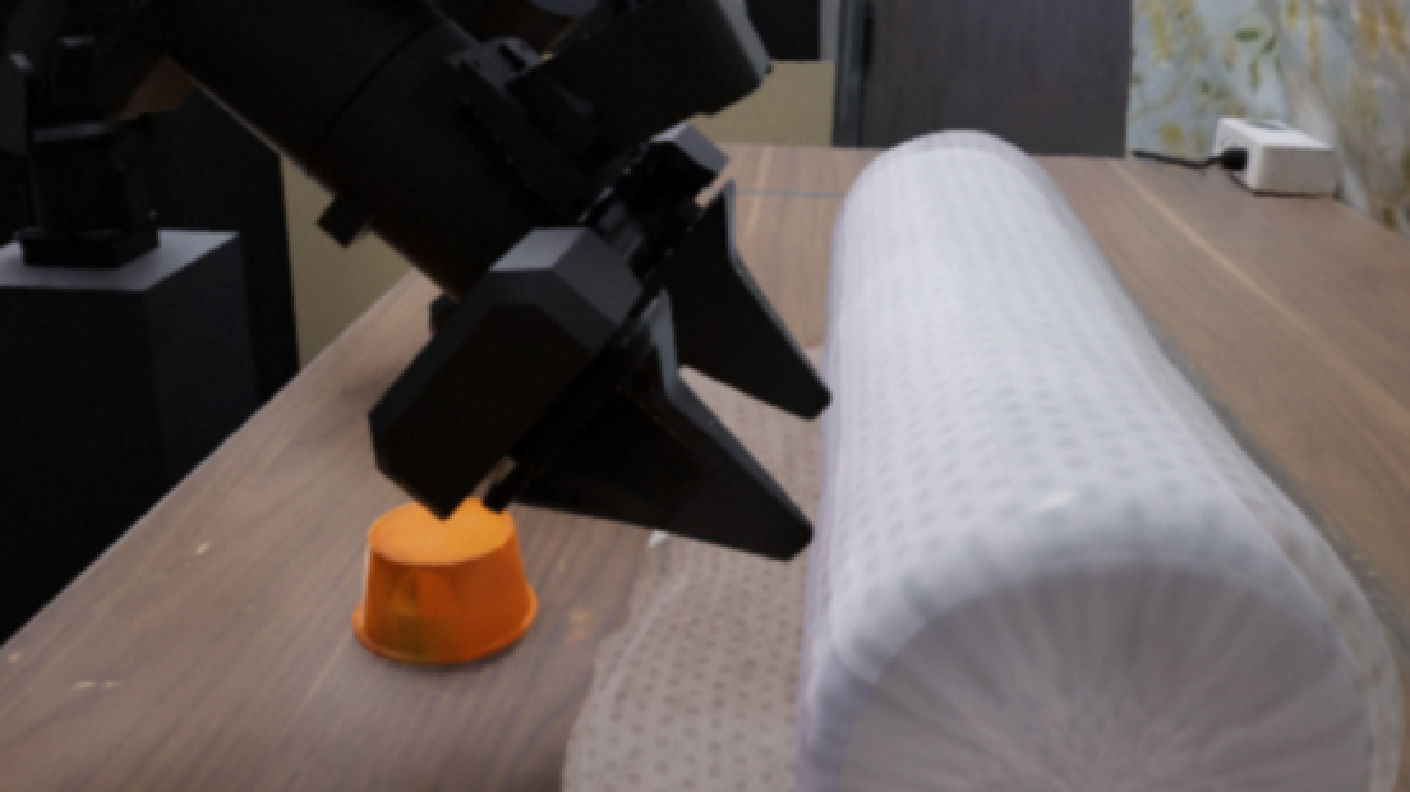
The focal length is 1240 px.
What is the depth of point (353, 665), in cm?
40.1
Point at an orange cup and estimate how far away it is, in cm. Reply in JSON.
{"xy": [409, 573], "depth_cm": 39.8}
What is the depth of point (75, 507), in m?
0.817
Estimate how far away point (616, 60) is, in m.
0.299
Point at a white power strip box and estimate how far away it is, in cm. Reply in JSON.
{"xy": [1258, 154], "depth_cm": 110.3}
